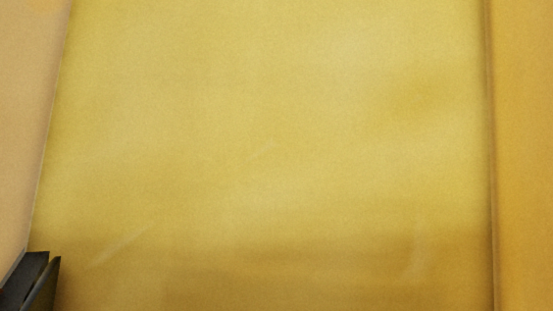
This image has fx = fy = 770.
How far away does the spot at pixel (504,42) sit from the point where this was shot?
68 millimetres
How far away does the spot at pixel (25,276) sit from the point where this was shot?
66 millimetres
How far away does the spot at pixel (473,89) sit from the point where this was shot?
76 millimetres
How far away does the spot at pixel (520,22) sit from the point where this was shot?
61 millimetres
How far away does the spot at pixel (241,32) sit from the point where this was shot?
77 millimetres
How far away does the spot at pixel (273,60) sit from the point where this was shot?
76 millimetres
